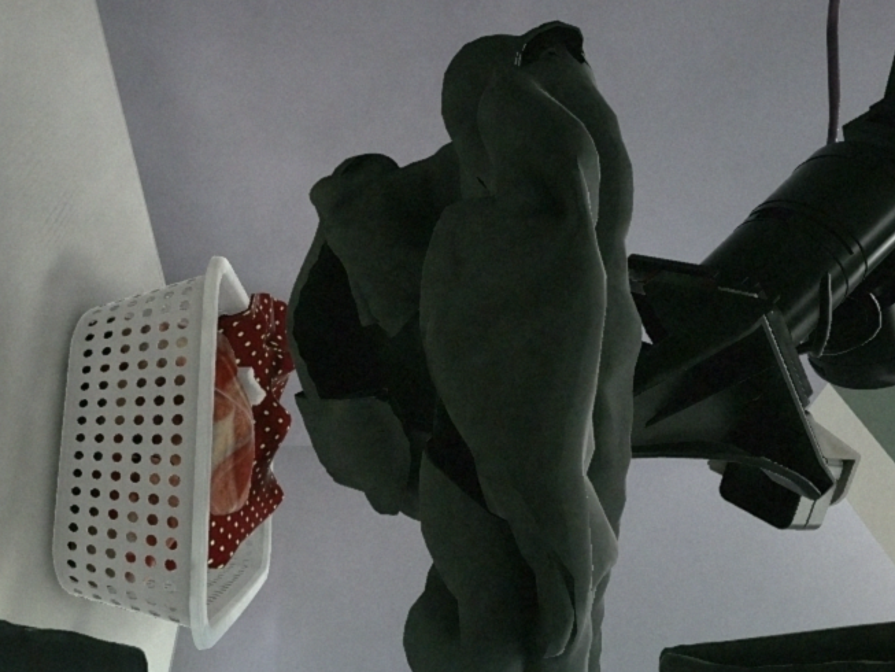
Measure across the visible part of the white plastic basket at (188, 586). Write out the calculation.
Actual span ≈ 21.8 cm
Opposite edges: (161, 286), (161, 619)
Span in pixels = 619 − 286 = 333 px
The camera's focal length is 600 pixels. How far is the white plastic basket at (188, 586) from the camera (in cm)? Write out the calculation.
Depth = focal length × actual span ÷ span in pixels = 600 × 21.8 ÷ 333 = 39.3 cm
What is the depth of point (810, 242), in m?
0.26
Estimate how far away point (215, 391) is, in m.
0.46
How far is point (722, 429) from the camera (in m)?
0.25
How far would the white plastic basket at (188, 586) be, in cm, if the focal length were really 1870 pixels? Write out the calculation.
Depth = focal length × actual span ÷ span in pixels = 1870 × 21.8 ÷ 333 = 122.4 cm
